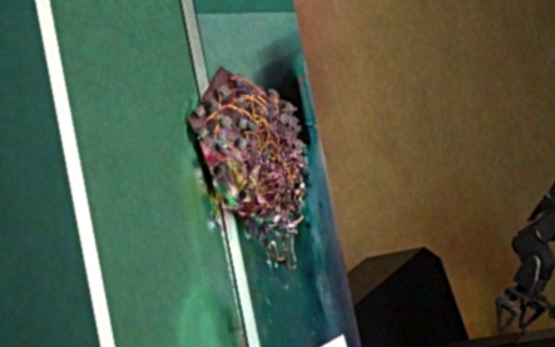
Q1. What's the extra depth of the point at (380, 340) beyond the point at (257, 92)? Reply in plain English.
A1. 3.9 feet farther.

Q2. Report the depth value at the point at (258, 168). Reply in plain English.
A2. Somewhere near 13.3 feet.

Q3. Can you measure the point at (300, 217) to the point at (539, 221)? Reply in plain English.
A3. About 2.1 feet apart.

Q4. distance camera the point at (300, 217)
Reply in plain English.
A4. Roughly 13.9 feet from the viewpoint.

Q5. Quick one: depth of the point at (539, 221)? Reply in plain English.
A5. 14.8 feet.

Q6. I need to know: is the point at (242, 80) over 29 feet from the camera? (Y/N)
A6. N

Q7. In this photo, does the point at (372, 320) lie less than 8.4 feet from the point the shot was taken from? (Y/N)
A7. N

